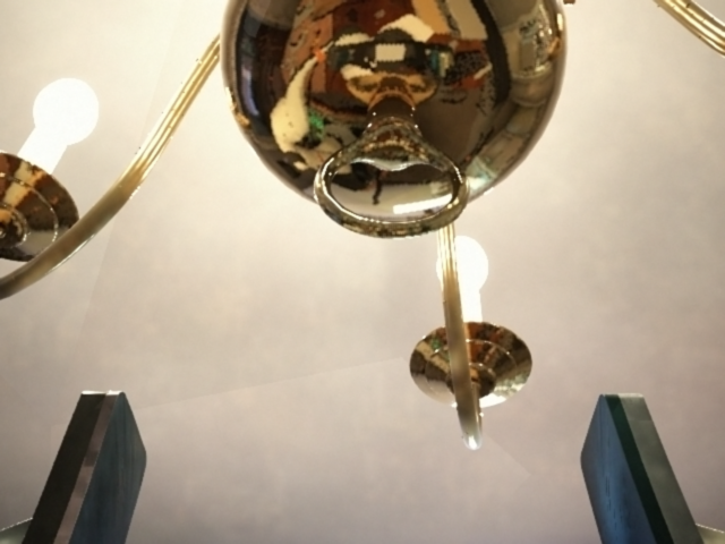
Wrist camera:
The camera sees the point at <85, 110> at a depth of 47.8 cm.
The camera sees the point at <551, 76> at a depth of 21.0 cm.
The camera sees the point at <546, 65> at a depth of 20.6 cm.
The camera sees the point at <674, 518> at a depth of 10.1 cm.
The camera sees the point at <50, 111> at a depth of 46.4 cm.
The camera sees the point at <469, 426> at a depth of 35.1 cm.
